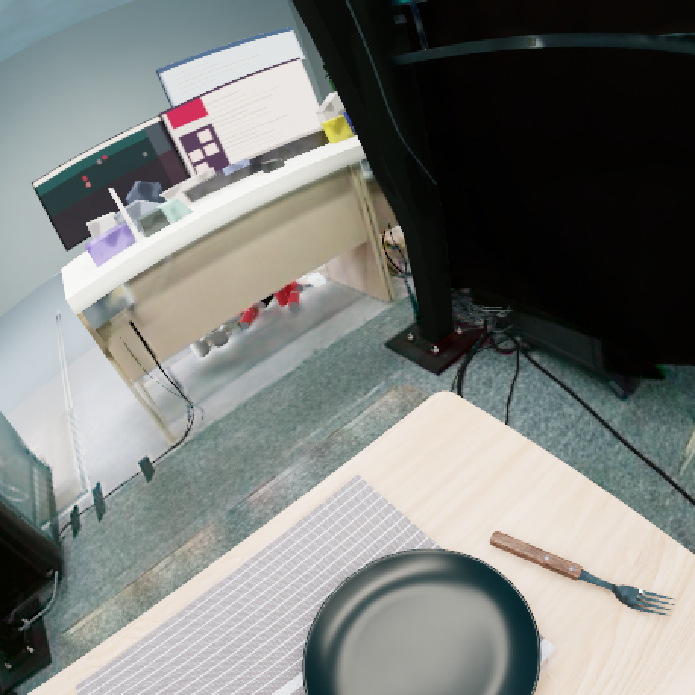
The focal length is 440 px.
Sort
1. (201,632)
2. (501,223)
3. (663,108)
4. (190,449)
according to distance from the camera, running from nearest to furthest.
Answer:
(201,632)
(663,108)
(501,223)
(190,449)

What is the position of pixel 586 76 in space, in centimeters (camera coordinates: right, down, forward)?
(59.4, -71.0, 86.9)

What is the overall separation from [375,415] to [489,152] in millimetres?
967

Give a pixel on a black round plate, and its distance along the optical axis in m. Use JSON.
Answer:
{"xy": [380, 650], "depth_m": 0.326}

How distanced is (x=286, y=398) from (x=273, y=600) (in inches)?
52.15

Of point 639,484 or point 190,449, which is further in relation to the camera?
point 190,449

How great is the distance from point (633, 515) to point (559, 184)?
108.7 centimetres

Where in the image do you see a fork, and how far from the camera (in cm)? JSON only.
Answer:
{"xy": [550, 562], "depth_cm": 35.2}

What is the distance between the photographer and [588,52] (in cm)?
81.9

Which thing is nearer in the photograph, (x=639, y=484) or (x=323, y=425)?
(x=639, y=484)

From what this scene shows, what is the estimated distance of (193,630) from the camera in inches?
15.17

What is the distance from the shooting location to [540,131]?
42.05 inches

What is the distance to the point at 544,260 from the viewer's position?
4.891ft

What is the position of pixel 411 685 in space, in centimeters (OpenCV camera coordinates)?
(6.0, 28.3, 29.4)

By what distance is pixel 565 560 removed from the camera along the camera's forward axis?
348 mm

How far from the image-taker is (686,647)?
0.247m

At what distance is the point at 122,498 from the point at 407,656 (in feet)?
5.081

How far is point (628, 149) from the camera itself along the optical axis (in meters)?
0.918

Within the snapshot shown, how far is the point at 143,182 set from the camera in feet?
4.937
